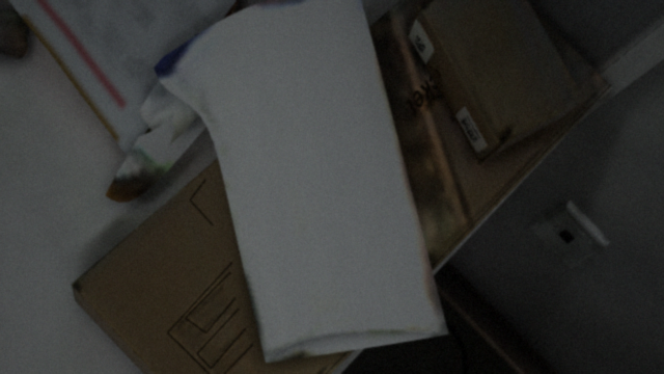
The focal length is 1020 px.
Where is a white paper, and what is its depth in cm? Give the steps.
Position in the image: (294, 121)
Endpoints: (250, 6), (342, 352)
Size in pixels = √((342 - 250)² + (352 - 6)²) = 358 px
Actual size ≈ 28.4 cm
Depth = focal length · actual size / size in pixels = 1020 · 28.4 / 358 = 80.9 cm
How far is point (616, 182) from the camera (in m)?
1.093
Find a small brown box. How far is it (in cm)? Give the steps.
Position in the image: (520, 65)
Endpoints: (439, 91), (545, 30)
Size in pixels = √((545 - 439)² + (91 - 30)²) = 122 px
Actual size ≈ 9.8 cm
Depth = focal length · actual size / size in pixels = 1020 · 9.8 / 122 = 81.9 cm
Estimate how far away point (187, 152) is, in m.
0.882
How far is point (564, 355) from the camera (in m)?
1.520
